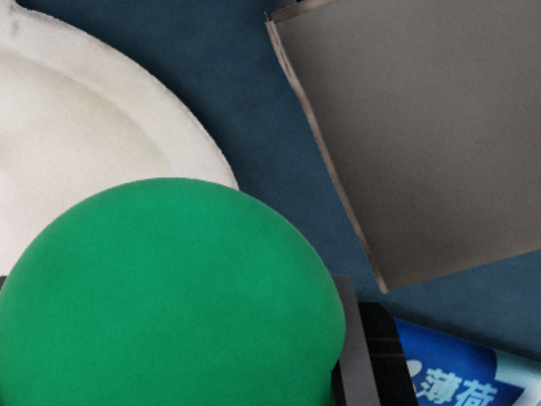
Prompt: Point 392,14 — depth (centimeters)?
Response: 16.8 cm

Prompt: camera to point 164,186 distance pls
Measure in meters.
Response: 0.121 m

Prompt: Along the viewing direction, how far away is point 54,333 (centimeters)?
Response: 10.4 cm

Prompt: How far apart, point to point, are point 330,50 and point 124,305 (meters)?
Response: 0.092 m

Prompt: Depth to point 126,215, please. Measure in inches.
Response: 4.4 in

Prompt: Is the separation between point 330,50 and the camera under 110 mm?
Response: no

